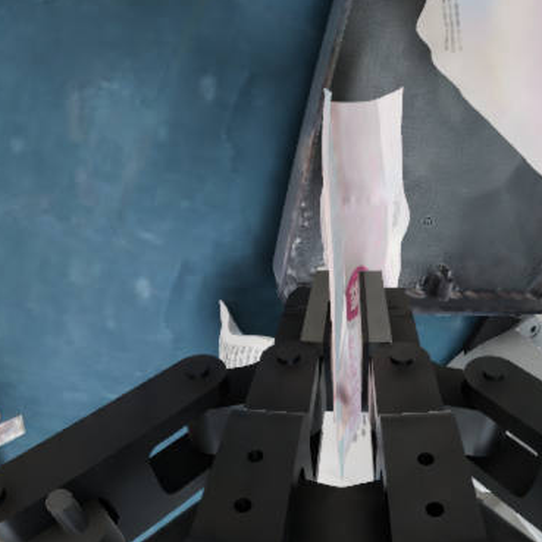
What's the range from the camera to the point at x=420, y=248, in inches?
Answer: 12.6
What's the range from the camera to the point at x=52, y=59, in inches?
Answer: 8.6
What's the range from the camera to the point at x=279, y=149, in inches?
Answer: 10.7
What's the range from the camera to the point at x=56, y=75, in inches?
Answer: 8.8
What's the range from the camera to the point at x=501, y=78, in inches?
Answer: 5.6
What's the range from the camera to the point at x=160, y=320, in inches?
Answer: 12.1
